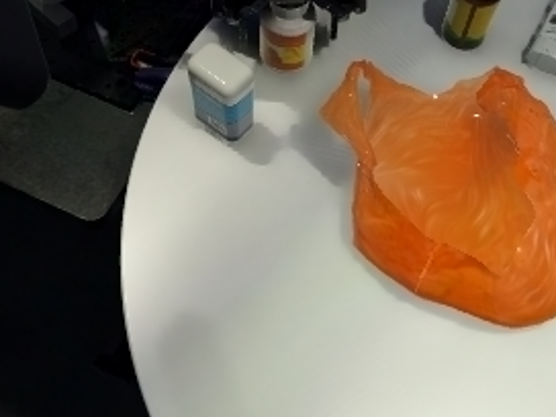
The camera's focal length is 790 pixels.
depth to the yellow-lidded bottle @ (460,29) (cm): 84
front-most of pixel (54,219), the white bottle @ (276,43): white bottle @ (276,43)
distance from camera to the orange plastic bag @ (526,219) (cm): 77
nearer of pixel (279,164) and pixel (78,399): pixel (279,164)
